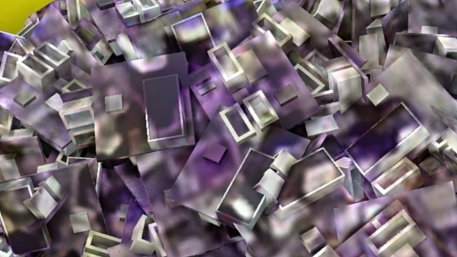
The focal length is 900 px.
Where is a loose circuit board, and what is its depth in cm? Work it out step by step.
Pixel: (154, 94)
Edges: (93, 115), (190, 105)
Span in the image = √((190 - 93)² + (115 - 105)²) = 98 px
True span ≈ 2.6 cm
Distance = focal length × true span / span in the image = 900 × 2.6 / 98 = 23.9 cm
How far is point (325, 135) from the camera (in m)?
0.22
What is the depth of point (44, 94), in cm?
26.6
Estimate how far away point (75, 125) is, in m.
0.25
